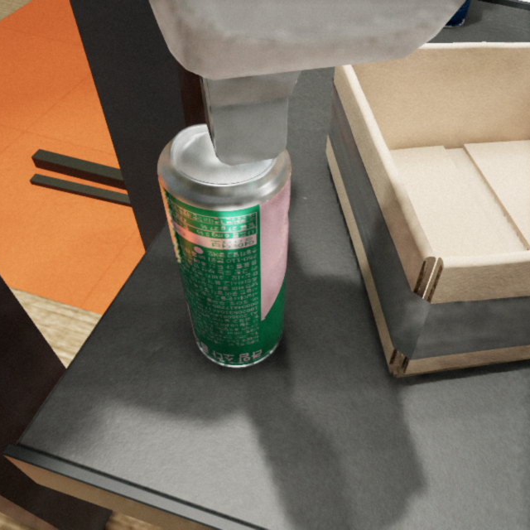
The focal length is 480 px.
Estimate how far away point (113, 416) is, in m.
0.252
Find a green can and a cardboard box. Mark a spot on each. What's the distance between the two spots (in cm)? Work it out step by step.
Green can: at (219, 231), depth ≈ 18.3 cm
Cardboard box: at (449, 250), depth ≈ 32.5 cm
Gap across the image ≈ 12.7 cm
Depth gap = 32.5 - 18.3 = 14.2 cm
Straight-line distance = sqrt(gap across the image^2 + depth gap^2) = sqrt(12.7^2 + 14.2^2) = 19.1 cm
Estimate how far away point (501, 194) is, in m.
0.363
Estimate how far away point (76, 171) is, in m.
1.329
